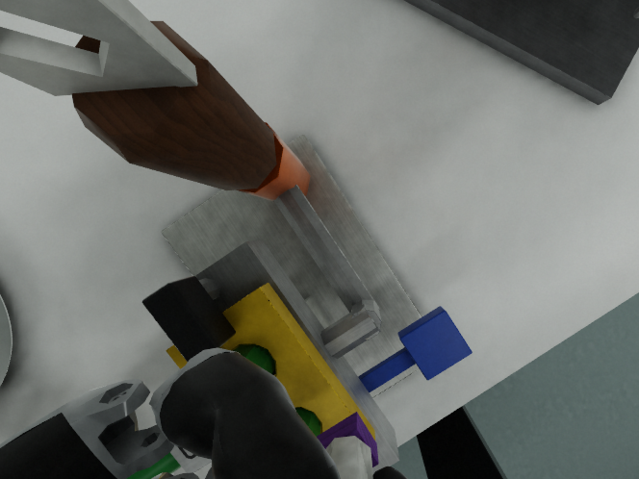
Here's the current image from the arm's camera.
Q: What distance is the surface at (429, 126) from the camera at? Reply in plain English.
A: Along the camera's viewing axis, the surface at (429, 126) is 23.3 centimetres out.
Q: What distance is the surface at (501, 0) from the camera at? Reply in plain English.
A: Along the camera's viewing axis, the surface at (501, 0) is 20.8 centimetres out.
Q: What distance is the grey base fixture at (370, 344) from the camera at? Reply in plain English.
A: Along the camera's viewing axis, the grey base fixture at (370, 344) is 23.5 centimetres out.
